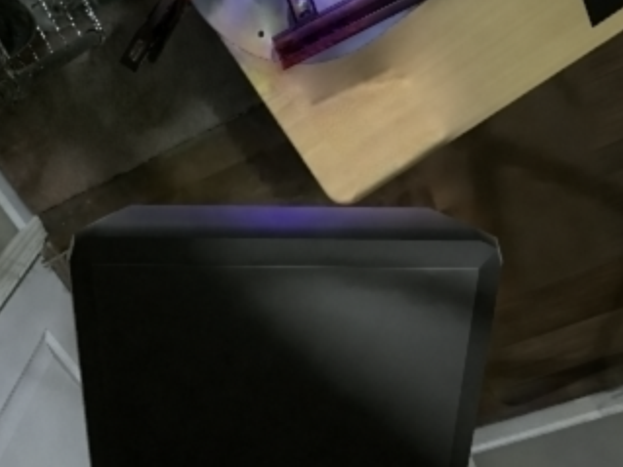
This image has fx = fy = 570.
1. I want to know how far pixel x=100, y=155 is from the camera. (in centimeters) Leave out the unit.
131.3
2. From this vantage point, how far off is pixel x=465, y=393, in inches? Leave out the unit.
3.4
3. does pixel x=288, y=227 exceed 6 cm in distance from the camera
Yep
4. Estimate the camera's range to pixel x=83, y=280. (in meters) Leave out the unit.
0.080
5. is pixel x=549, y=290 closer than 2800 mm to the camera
Yep
